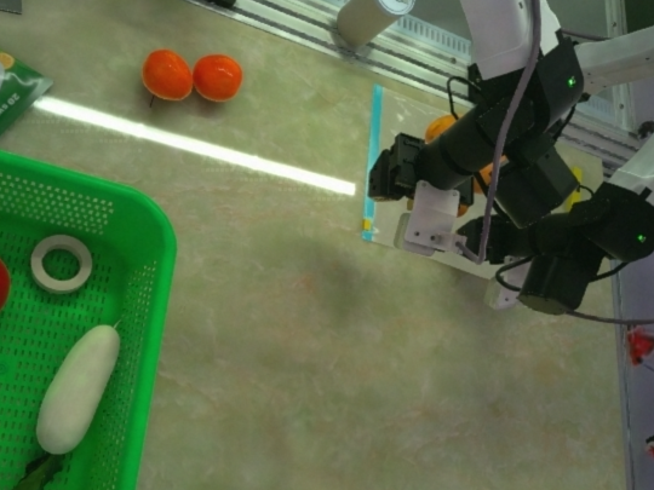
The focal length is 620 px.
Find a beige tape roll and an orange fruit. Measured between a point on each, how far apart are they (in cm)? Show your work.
Beige tape roll: at (82, 257), depth ≈ 65.9 cm
Orange fruit: at (175, 80), depth ≈ 71.9 cm
Gap across the image ≈ 22.5 cm
Depth gap = 71.9 - 65.9 = 6.0 cm
Straight-line distance = √(gap across the image² + depth gap²) = √(22.5² + 6.0²) = 23.3 cm
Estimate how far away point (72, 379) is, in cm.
59.9
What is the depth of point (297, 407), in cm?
75.3
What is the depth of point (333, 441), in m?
0.764
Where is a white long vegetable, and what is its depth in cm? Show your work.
Position in the image: (55, 426)
Opposite edges: (40, 407), (88, 429)
Apparent size = √((88 - 40)² + (429 - 407)²) = 53 px
Real size ≈ 4.9 cm
Depth = focal length × real size / apparent size = 620 × 4.9 / 53 = 57.3 cm
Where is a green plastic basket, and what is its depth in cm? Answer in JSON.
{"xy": [144, 240], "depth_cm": 64.9}
